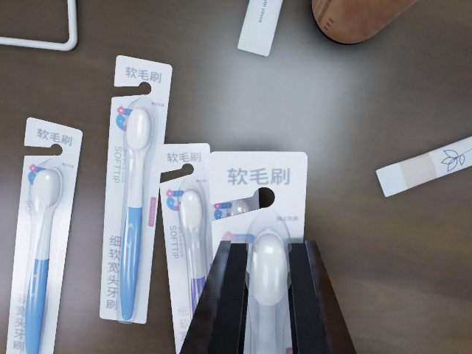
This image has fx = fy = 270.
the white wire rack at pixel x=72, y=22 distance from fingertips ... 21.5 cm.
L/R of the white strip packet at pixel x=250, y=36 w.r.t. gripper ... Left.
the toothbrush packet at pixel x=137, y=115 left/right of gripper ... Left.
